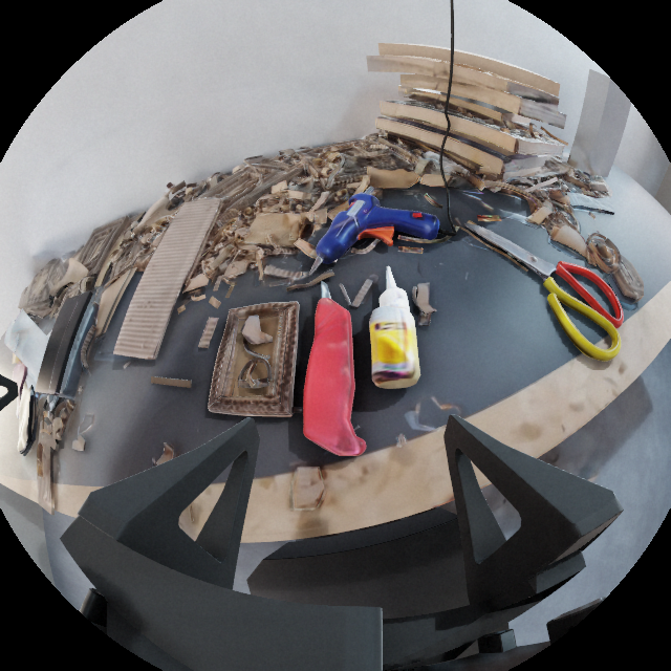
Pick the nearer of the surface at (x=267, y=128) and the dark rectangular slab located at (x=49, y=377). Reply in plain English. That would be the dark rectangular slab located at (x=49, y=377).
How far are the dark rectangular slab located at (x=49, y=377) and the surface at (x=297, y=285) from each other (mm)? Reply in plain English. It comes to 367 mm.
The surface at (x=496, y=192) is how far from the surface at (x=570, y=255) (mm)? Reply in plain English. Roughly 150 mm.
